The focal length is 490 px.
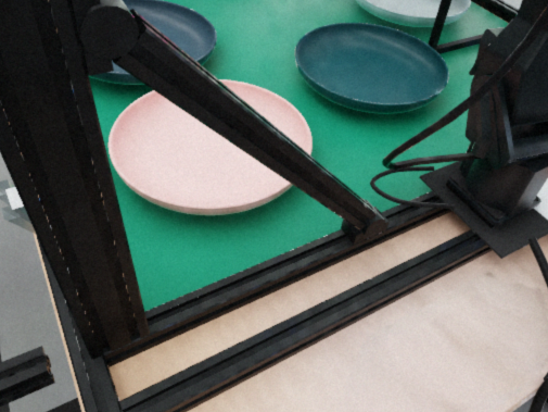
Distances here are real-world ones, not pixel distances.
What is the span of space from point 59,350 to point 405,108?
3.234 feet

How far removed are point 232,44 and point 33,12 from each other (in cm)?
51.7

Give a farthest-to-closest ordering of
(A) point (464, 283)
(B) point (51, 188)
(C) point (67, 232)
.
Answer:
(A) point (464, 283) → (C) point (67, 232) → (B) point (51, 188)

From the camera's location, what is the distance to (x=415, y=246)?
44.7cm

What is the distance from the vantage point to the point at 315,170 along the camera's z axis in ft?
1.042

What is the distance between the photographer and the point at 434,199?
0.468 metres

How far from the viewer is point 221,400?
0.346 m

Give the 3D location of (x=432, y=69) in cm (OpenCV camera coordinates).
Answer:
(21.2, -18.3, 62.6)

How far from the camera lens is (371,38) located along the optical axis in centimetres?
67.3

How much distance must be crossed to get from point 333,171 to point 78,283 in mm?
290

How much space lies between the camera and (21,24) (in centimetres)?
17.3

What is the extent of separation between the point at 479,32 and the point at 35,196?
732 mm

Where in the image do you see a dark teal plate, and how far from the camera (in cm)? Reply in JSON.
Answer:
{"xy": [372, 65], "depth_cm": 64.2}

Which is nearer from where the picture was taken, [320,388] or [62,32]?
[62,32]

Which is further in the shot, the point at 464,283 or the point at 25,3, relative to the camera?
the point at 464,283

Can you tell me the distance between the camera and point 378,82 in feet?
2.019

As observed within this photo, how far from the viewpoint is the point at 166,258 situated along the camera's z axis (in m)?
0.420

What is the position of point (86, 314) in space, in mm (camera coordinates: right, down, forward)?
(-115, 66, 311)
